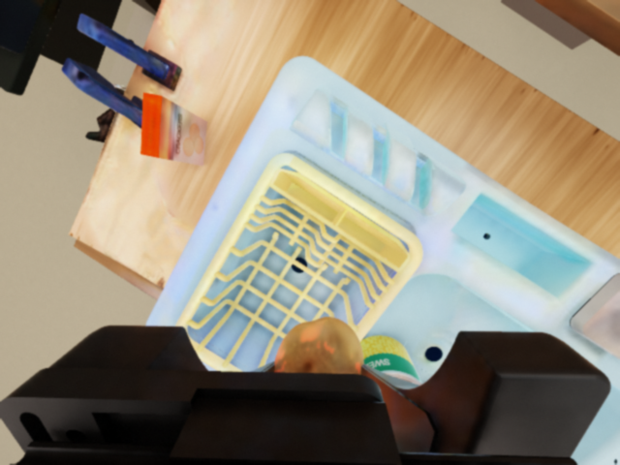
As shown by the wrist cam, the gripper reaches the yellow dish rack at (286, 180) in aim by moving up.
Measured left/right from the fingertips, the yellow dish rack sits 1.0 inches left.
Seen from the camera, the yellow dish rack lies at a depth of 7.2 inches.
